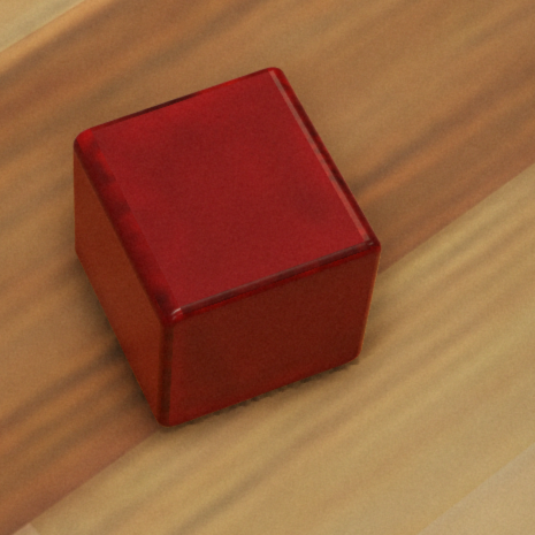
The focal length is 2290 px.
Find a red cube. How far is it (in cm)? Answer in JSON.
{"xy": [229, 287], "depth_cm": 27.4}
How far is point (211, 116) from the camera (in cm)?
28.8
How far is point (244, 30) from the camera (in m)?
0.33
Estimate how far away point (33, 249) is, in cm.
31.0
